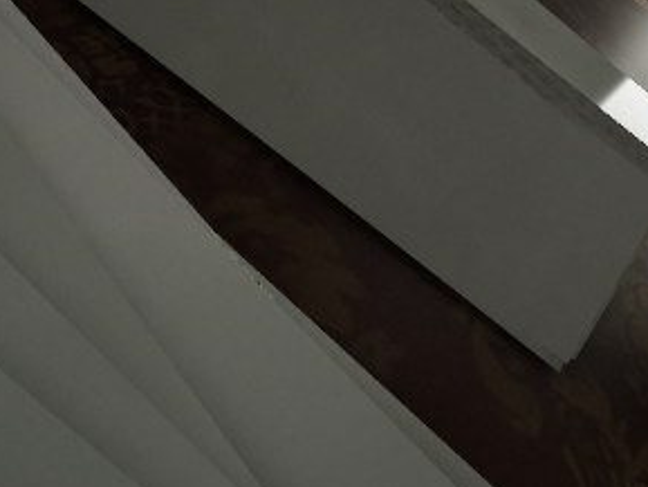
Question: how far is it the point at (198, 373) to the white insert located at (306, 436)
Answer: 0.03 m

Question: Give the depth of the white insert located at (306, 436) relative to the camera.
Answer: 0.13 m

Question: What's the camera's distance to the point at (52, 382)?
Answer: 0.12 m

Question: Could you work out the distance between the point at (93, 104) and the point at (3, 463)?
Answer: 0.11 m

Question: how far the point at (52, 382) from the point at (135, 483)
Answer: 0.03 m

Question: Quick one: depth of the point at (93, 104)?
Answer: 0.17 m

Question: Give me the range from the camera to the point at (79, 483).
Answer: 0.10 m

